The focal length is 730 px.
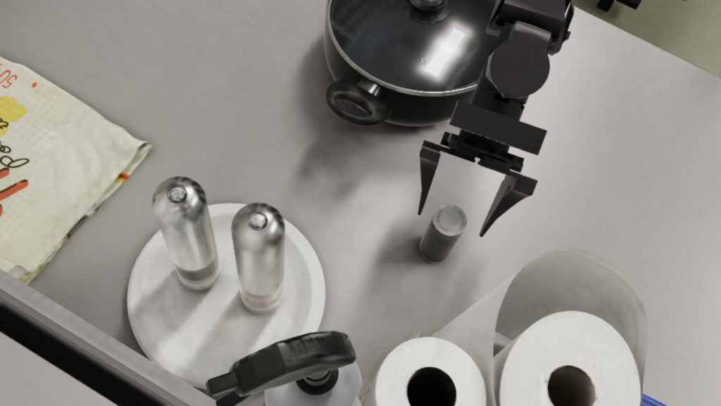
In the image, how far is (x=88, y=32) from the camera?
101.3cm

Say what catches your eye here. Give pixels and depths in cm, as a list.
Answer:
- black cylindrical container (439, 252): 89.0 cm
- silver mill (192, 279): 83.6 cm

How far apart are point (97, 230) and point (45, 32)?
0.31 meters

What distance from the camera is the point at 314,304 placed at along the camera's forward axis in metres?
0.86

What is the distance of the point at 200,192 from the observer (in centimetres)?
69.7

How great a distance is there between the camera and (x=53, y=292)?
857 millimetres

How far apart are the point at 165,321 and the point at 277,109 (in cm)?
32.1

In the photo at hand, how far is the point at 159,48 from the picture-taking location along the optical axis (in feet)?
3.33

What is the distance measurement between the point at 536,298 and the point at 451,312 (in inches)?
6.35

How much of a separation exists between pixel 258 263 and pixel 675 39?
2.02m

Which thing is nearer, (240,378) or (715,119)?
(240,378)

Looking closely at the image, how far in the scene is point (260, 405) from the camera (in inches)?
32.60

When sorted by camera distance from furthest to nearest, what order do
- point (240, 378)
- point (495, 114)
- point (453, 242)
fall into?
point (453, 242)
point (495, 114)
point (240, 378)

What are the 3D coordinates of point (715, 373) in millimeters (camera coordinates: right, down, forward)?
(437, 209, 900)

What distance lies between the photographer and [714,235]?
98.1cm

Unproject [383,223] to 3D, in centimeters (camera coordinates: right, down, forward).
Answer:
(2.9, 2.6, 93.8)

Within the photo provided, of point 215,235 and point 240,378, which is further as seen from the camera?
point 215,235

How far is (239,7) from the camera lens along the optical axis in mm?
1057
